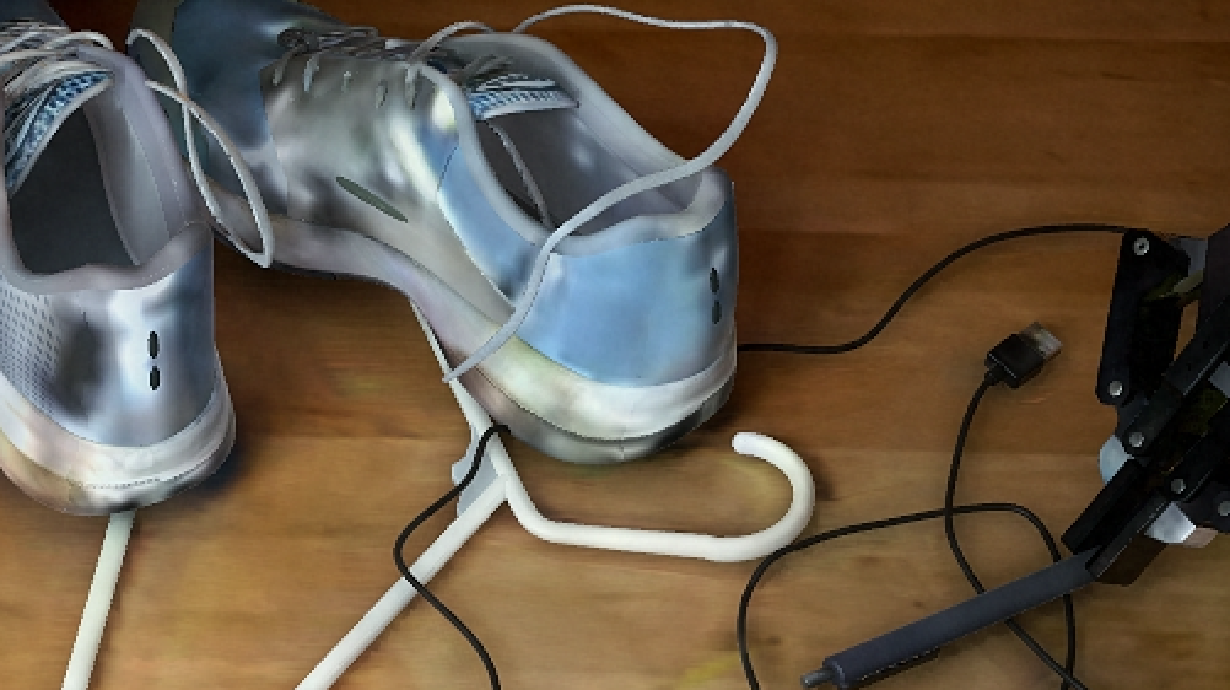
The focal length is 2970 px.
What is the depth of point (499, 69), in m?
1.025
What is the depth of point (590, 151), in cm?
104.0
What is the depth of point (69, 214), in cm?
107.6
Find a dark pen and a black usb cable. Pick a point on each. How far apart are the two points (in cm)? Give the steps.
Dark pen: at (909, 644), depth ≈ 97.1 cm
Black usb cable: at (1034, 352), depth ≈ 106.4 cm
Difference across the image ≈ 12.1 cm
Depth difference = 106.4 - 97.1 = 9.3 cm
Total distance = sqrt(difference across the image^2 + depth difference^2) = sqrt(12.1^2 + 9.3^2) = 15.3 cm
